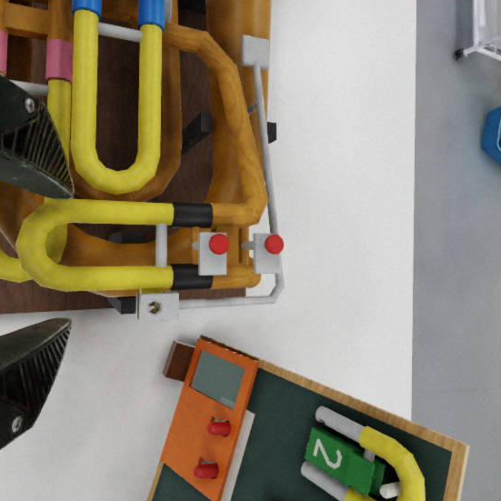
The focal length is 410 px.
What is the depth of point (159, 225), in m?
0.22
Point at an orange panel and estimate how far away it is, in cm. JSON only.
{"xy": [191, 443], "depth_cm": 32.5}
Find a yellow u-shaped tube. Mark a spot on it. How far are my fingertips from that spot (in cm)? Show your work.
Where the fingertips would meet: at (68, 257), depth: about 19.9 cm
Yellow u-shaped tube: at (75, 207), depth: about 19.9 cm
Forward = object depth - fingertip depth = 19.9 - 19.9 = 0.0 cm
Right of the fingertips: about 0.3 cm
Down from the fingertips: about -2.4 cm
Distance = sqrt(forward^2 + right^2 + down^2) = sqrt(0.0^2 + 0.3^2 + (-2.4)^2) = 2.4 cm
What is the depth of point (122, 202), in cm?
21.1
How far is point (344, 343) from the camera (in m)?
0.44
